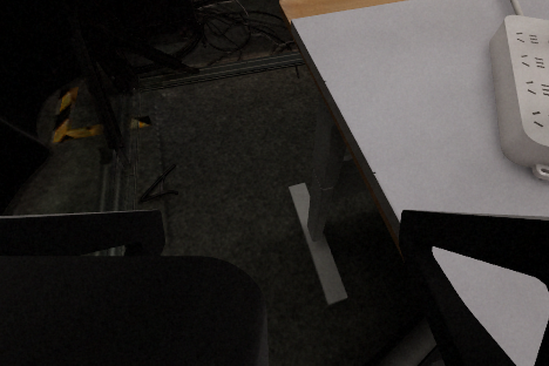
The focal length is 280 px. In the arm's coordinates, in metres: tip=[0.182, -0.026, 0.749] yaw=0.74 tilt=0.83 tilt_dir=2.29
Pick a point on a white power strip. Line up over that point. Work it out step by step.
White power strip: at (530, 90)
Where the gripper would land: (292, 328)
Offset right in the image ≈ 0.229 m
Offset up in the image ≈ 0.170 m
Image right, in the arm's axes = (cos(yaw), sin(yaw)) = (cos(0.74), sin(0.74)) = (0.738, 0.674)
Image up, in the arm's axes = (-sin(yaw), cos(yaw)) = (-0.674, 0.738)
Move = offset right · image right + offset up · image up = 0.229 · (0.738, 0.674) + 0.170 · (-0.674, 0.738) = (0.054, 0.280) m
Target = tip + move = (0.182, -0.026) + (0.054, 0.280) = (0.236, 0.254) m
Length of the move = √(0.054² + 0.280²) = 0.285 m
Already lined up (within 0.02 m)? 0.285 ≥ 0.02, so no
